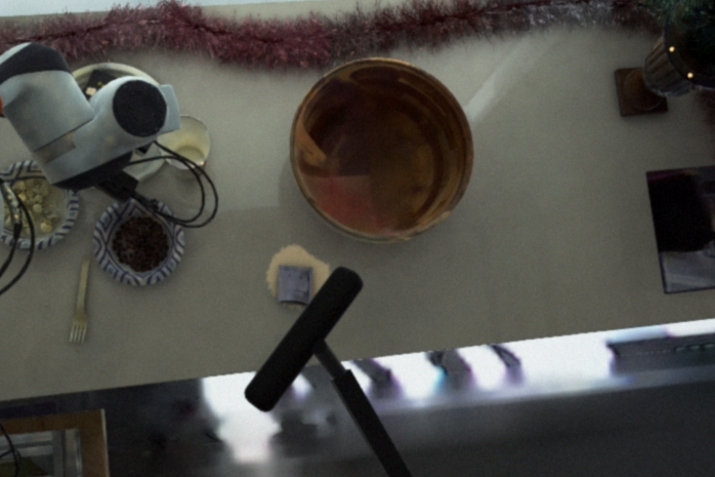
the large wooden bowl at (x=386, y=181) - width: 1 foot.
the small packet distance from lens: 4 feet.
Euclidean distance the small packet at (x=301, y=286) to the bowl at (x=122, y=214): 1 foot.
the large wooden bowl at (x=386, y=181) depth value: 4 feet.
